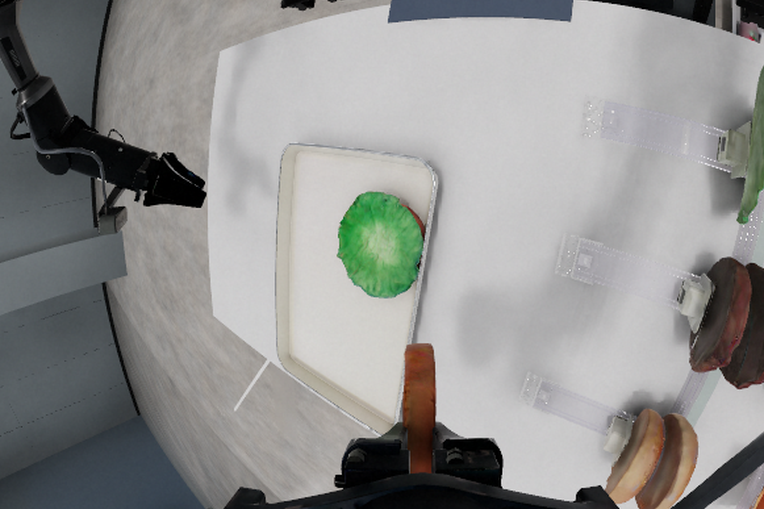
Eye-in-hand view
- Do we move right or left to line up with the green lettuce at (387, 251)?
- Left, I think.
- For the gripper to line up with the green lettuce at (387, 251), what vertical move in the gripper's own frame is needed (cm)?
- That's 11.2 cm up, gripper frame.
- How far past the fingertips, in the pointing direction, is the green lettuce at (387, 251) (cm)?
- The green lettuce at (387, 251): 21.0 cm.
